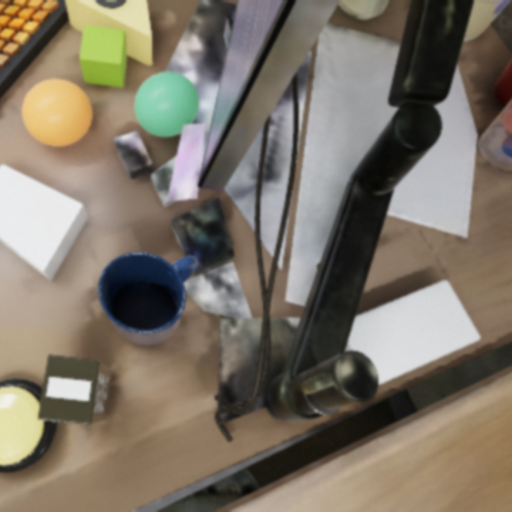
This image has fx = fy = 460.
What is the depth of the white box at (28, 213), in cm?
50.5
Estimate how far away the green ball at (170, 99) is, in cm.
54.5
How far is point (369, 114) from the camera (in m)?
0.631
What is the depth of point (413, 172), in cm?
60.8
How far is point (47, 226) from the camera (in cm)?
50.7
